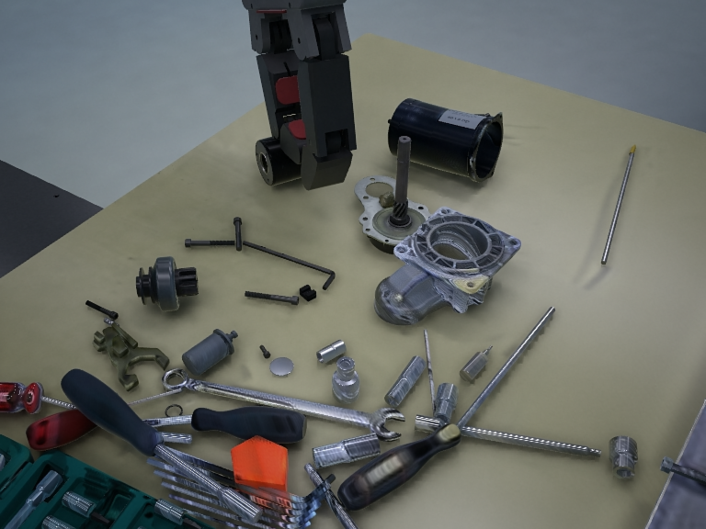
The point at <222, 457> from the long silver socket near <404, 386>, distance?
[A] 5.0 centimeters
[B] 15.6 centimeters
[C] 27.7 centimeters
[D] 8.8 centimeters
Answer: [B]
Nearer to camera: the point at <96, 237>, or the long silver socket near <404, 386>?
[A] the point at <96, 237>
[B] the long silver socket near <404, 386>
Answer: [B]
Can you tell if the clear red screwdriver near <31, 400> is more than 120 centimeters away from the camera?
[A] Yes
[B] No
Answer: [B]
